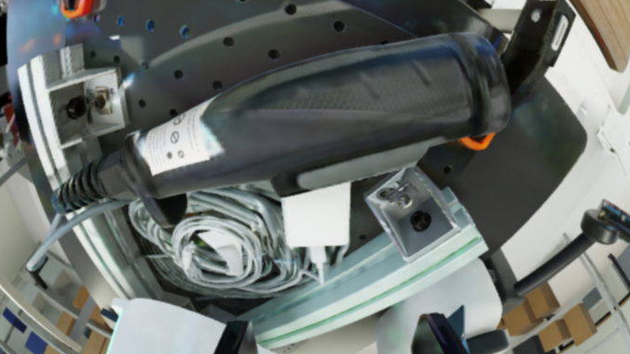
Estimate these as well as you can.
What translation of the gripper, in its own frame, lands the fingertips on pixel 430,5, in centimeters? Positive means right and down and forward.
[+5.4, -13.9, +5.9]
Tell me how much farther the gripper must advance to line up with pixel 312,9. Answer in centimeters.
5.2
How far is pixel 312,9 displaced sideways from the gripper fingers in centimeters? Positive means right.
-1.0
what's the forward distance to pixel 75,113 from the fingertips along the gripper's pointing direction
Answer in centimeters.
4.0
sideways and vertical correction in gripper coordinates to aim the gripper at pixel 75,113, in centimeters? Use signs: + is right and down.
[-15.5, -8.7]
